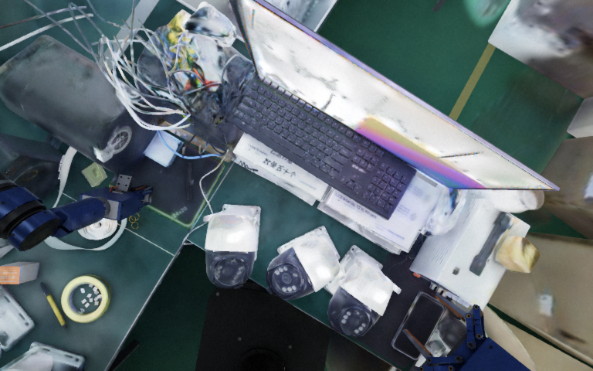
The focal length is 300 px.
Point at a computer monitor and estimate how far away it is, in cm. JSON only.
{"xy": [442, 161], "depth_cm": 58.1}
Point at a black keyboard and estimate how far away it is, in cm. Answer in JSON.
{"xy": [286, 124], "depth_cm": 70.7}
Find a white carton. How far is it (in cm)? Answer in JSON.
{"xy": [416, 211], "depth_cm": 73.0}
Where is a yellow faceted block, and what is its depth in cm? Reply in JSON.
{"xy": [513, 257], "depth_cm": 62.7}
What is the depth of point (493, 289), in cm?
67.3
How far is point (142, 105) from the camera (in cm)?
63.6
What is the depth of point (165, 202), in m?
0.791
